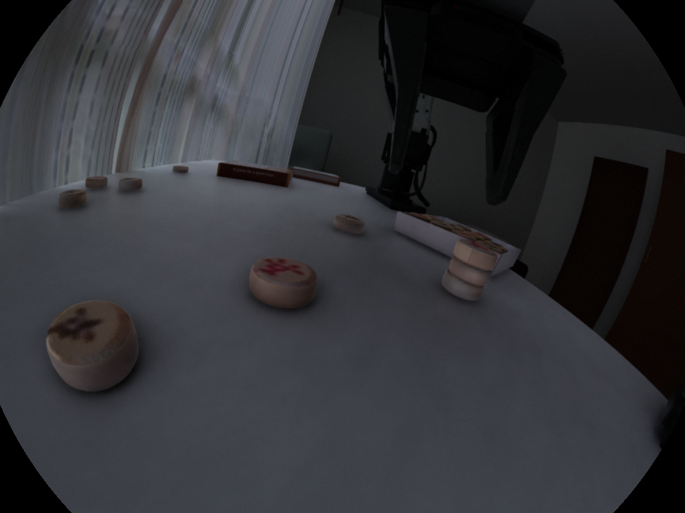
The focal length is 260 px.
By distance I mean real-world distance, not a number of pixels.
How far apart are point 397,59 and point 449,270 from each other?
119 millimetres

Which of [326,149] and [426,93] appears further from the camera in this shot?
[326,149]

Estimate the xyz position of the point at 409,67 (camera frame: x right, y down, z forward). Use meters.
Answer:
(0.028, -0.080, 0.086)

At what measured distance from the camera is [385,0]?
0.082 meters

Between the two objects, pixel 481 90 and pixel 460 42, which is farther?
pixel 481 90

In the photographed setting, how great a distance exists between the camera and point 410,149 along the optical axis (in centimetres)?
42.8

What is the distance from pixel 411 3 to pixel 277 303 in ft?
0.515

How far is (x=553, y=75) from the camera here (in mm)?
69

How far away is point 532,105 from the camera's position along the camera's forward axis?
0.256ft

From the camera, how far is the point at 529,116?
8.0 centimetres

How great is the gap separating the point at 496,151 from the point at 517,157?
0.026 meters

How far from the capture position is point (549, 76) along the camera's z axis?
0.070 meters

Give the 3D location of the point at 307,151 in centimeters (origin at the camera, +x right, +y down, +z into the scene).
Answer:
(-22.1, -66.2, 151.5)

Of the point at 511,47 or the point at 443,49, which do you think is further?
the point at 443,49

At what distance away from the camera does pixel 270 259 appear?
102mm

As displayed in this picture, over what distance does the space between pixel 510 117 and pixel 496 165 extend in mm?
39

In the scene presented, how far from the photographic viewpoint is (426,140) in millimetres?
412
